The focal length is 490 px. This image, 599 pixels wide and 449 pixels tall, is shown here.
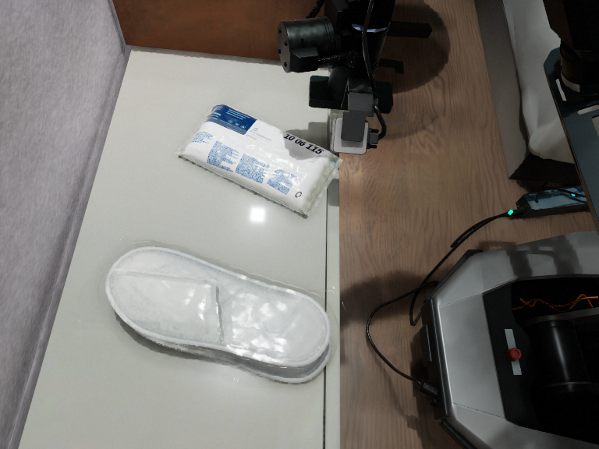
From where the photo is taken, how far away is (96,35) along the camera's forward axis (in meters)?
0.68

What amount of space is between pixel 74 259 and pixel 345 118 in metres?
0.38

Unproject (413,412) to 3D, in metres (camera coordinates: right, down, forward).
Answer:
(0.268, 0.443, 1.143)

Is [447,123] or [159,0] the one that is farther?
[447,123]

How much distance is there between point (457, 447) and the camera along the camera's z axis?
3.659 ft

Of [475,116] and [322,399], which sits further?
[475,116]

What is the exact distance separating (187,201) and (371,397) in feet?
2.41

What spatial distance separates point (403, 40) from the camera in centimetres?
172.6

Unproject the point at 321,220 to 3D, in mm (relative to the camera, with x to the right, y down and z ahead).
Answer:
(30, -6, 664)

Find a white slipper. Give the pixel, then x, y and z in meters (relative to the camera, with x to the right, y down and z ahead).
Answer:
(250,330), at (-0.055, 0.120, 0.549)

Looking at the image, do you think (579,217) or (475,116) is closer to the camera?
(579,217)

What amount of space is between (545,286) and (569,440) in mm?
370

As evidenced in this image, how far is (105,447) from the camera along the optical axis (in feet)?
1.70

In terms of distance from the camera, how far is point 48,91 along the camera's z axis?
55.7 cm

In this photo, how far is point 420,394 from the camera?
1163 mm

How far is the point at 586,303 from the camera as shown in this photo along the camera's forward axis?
3.720 feet

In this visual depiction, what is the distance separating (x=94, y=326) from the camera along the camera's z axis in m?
0.57

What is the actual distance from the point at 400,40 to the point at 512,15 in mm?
368
